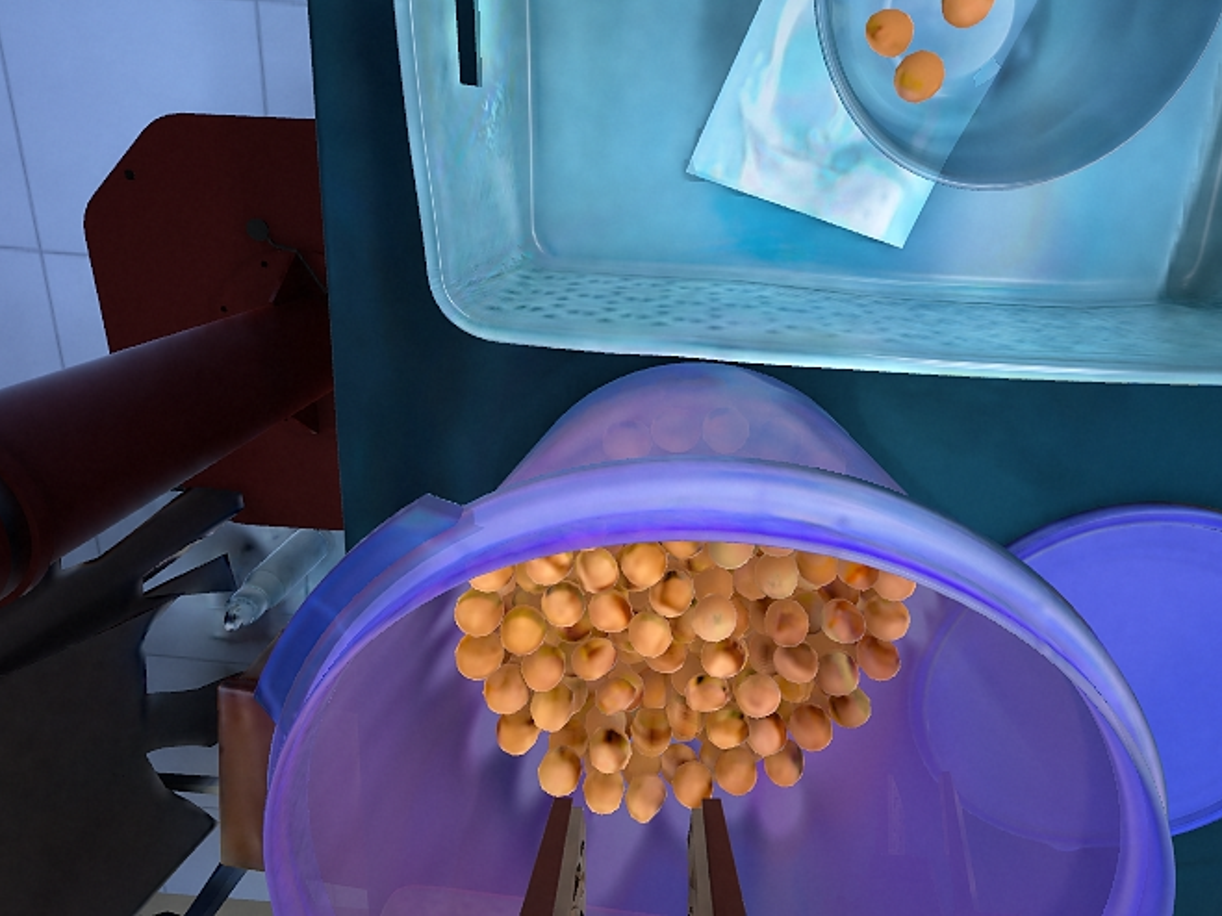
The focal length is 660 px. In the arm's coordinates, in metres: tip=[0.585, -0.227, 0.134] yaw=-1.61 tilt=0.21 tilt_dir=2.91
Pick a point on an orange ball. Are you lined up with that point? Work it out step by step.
Orange ball: at (920, 73)
Where the gripper would land: (659, 523)
Gap right in the picture: about 0.090 m
Gap up in the picture: about 0.156 m
Picture right, in the arm's axes = (cos(yaw), sin(yaw)) = (cos(-1.61), sin(-1.61)) = (-0.039, -0.999)
Picture up, in the arm's axes = (-sin(yaw), cos(yaw)) = (0.999, -0.039)
Move = gap right * picture right + gap up * picture up = 0.090 * (-0.039, -0.999) + 0.156 * (0.999, -0.039) = (0.152, -0.096) m
Target = tip + move = (0.585, -0.227) + (0.152, -0.096) = (0.737, -0.323) m
Length of the move = sqrt(0.152^2 + (-0.096)^2) = 0.180 m
Lined up (within 0.02 m)? 0.180 >= 0.02, so no
